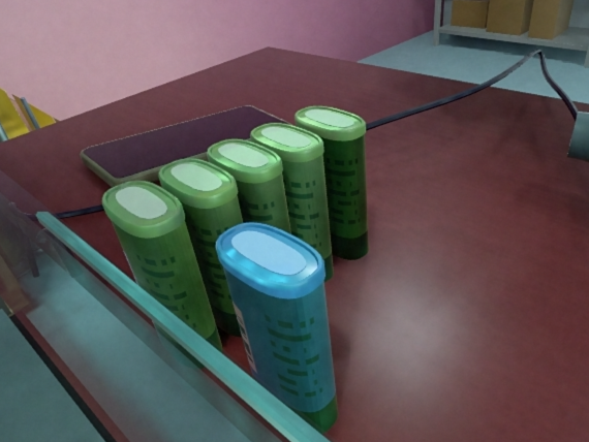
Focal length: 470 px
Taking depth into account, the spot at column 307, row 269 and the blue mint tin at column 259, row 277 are 1.4 centimeters apart.
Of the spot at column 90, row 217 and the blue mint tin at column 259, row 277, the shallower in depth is the blue mint tin at column 259, row 277.
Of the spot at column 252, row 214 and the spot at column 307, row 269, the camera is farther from the spot at column 252, row 214.
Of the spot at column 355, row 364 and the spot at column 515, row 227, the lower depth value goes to the spot at column 355, row 364.
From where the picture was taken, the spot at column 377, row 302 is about 23.1 centimeters away.
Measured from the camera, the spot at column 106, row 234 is 31.1 centimeters away.
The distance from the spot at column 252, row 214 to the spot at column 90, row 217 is 17.4 centimeters.
